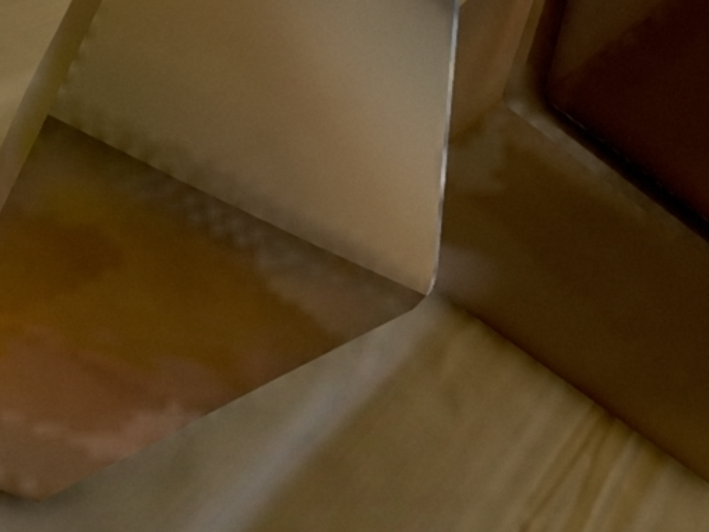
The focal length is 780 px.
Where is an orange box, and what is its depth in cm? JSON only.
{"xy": [218, 207], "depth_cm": 6.8}
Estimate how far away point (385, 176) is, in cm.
7.8
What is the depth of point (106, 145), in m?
0.065
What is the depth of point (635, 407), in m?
0.285
